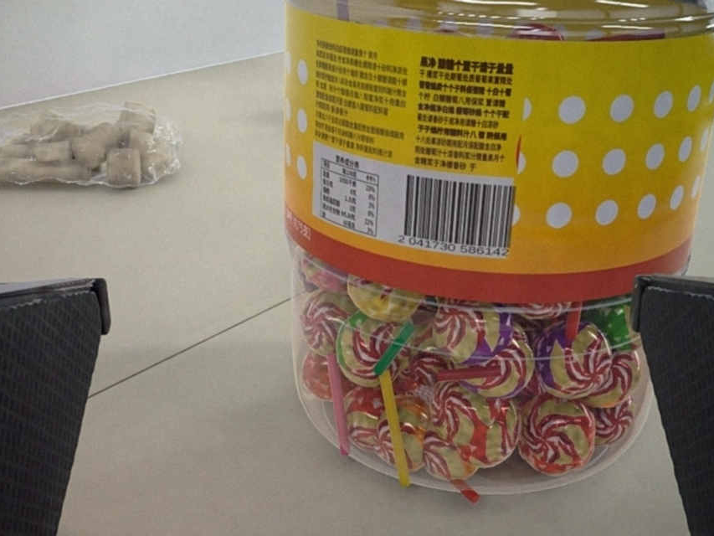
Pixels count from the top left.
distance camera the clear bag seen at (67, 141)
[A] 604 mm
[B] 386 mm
A
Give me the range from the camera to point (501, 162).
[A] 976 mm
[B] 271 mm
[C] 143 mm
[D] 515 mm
B
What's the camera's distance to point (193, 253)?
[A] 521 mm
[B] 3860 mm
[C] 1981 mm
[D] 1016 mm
A
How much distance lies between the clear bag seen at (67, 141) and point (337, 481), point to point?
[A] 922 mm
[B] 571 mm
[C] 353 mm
C
